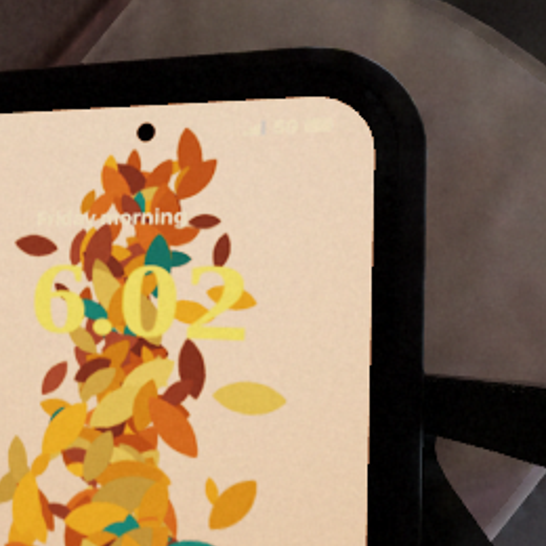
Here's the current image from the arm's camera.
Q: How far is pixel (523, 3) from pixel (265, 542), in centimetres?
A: 63.0 centimetres
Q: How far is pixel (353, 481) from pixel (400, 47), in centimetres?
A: 12.0 centimetres
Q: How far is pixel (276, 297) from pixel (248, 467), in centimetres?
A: 2.5 centimetres
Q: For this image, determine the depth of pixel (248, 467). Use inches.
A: 2.6 inches
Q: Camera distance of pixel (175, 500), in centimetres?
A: 6.5 centimetres
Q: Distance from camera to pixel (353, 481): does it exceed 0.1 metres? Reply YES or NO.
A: NO
